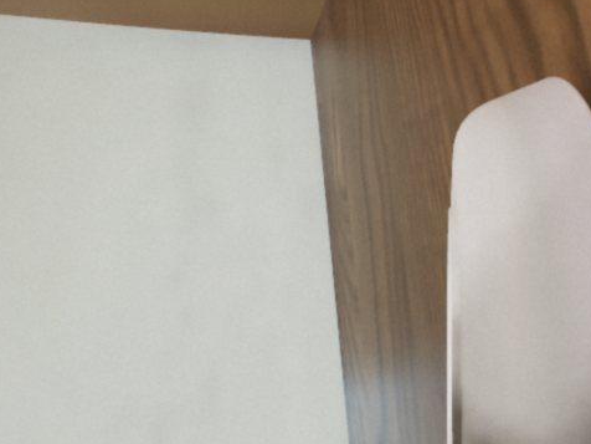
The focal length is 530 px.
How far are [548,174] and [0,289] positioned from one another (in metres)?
0.44

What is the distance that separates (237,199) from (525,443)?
43.8 cm

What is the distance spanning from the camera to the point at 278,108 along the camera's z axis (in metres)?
0.53

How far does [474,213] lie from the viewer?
0.08 metres

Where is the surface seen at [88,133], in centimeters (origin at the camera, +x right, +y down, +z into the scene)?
(-18.3, -7.9, 48.3)

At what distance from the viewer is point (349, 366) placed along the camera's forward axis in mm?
436

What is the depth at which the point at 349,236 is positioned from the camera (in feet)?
1.43

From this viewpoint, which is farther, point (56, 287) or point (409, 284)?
point (56, 287)

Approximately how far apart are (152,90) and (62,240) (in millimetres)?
162

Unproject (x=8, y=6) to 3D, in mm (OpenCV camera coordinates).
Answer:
(-258, -194, 491)

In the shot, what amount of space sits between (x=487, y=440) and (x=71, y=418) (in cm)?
40.9

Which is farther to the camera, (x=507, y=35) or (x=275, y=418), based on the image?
(x=275, y=418)

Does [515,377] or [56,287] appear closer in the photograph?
[515,377]

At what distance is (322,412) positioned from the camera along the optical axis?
1.452ft

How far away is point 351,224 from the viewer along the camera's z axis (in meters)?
0.43

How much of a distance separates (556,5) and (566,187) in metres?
0.15

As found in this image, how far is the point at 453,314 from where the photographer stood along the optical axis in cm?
9.8

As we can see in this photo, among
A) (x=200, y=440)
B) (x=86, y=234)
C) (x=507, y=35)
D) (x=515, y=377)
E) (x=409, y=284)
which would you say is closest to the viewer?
(x=515, y=377)

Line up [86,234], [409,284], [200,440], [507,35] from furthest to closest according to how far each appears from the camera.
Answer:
[86,234] > [200,440] > [409,284] > [507,35]

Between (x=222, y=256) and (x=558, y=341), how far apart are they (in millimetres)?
417

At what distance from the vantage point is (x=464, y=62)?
0.25m

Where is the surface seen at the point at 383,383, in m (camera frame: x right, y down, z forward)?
(0.060, 0.110, 0.362)

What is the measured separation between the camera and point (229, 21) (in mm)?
526
